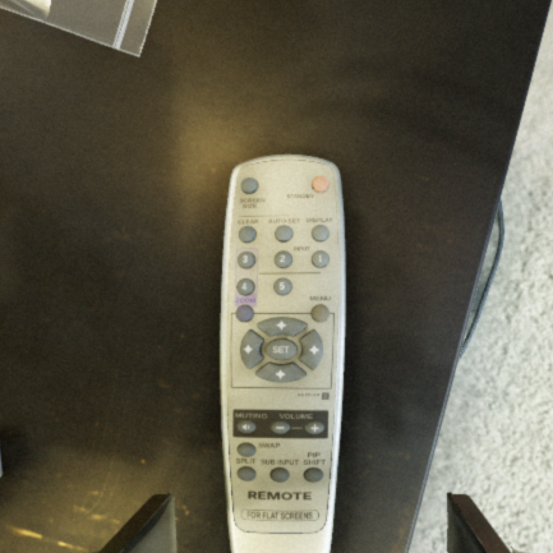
How much do I need to move up or down, in my own frame, to center the gripper on the silver remote controller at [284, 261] in cm? Answer in a sentence.
Answer: The up/down offset of the silver remote controller from the tool axis, in the end effector's frame, is 8.4 centimetres up.
The silver remote controller — how far ahead of the fingertips along the approach axis in cm? Answer in a sentence.
Answer: The remaining forward travel before the fingers are even with the silver remote controller is 1.9 centimetres.
How far left or right of the fingertips is the silver remote controller in cm? Answer in a sentence.
Answer: The lateral move that lines the hand up with the silver remote controller is 1.2 centimetres to the left.
Need the left-right offset of the point at [142, 429] wrt the fingertips. Answer in cm. Answer in a sentence.
Answer: The sideways correction needed to align the end effector with the point at [142, 429] is 7.3 centimetres to the left.
Which vertical way does the arm shift, in its camera's picture, to aim straight at the point at [234, 221]? Answer in a sentence.
Answer: To be aimed dead at the point at [234, 221], I should move in my camera view up.
side-to-side offset of the point at [234, 221] from fingertips
Answer in cm. Answer in a sentence.
Answer: Lining my fingers up with the point at [234, 221] takes a sideways move of 3.2 centimetres to the left.
Please tell me the depth of the point at [142, 429] as seen from the camera. Answer in cm. Answer in a sentence.
Answer: The distance from the camera to the point at [142, 429] is 16.7 centimetres.
